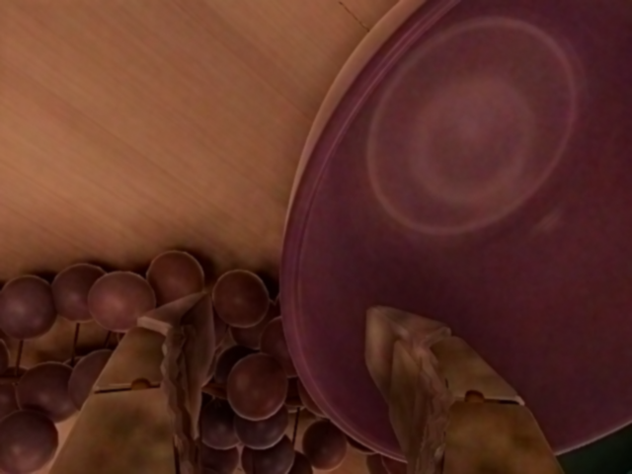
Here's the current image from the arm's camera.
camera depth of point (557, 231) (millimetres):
258
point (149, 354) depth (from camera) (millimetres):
139
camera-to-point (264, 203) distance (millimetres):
236
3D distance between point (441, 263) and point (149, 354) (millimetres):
138
